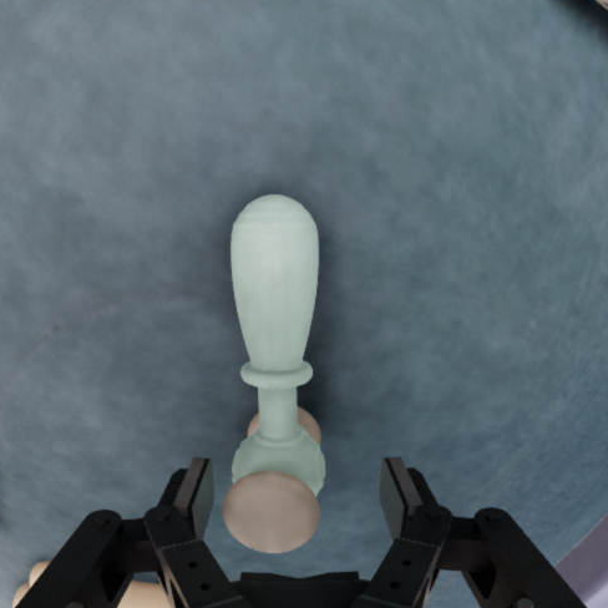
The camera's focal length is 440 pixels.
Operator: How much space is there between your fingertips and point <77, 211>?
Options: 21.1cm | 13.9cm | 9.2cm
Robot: 13.9cm
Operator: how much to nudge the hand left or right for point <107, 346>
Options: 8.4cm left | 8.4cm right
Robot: 8.4cm left
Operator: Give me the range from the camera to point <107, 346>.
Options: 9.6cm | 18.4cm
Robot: 18.4cm
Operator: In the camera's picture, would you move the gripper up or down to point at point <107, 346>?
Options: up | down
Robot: up
